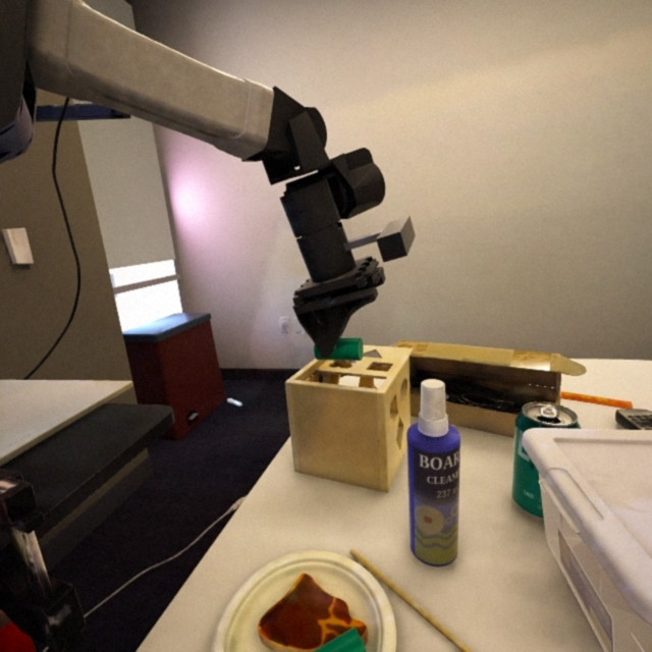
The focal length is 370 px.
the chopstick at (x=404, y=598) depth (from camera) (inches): 13
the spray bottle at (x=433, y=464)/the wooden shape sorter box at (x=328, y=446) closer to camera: spray bottle
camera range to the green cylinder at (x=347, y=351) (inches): 19
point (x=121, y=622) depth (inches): 44
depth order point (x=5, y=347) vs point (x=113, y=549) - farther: point (x=113, y=549)
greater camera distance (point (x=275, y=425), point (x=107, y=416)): point (x=275, y=425)
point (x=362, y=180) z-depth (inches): 17
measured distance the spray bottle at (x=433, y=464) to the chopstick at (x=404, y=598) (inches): 5
